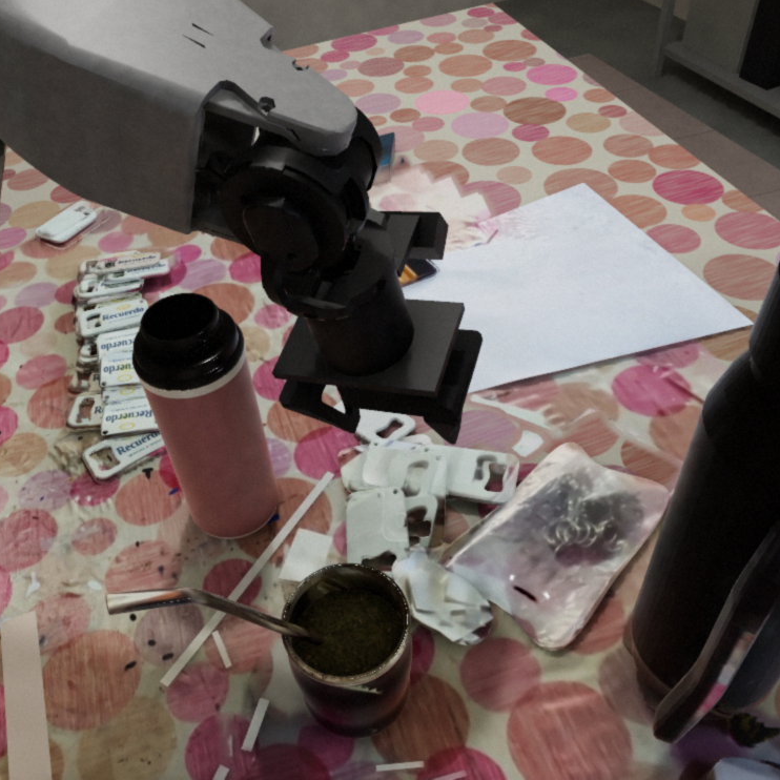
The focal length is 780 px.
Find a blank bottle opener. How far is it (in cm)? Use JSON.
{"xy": [378, 533], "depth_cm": 61.1}
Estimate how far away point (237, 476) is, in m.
0.58
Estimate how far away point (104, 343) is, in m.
0.79
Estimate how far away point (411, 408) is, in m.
0.45
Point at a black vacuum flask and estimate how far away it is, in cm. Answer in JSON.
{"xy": [757, 579], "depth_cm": 32.2}
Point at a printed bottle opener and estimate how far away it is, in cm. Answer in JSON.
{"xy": [152, 444], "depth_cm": 70.9}
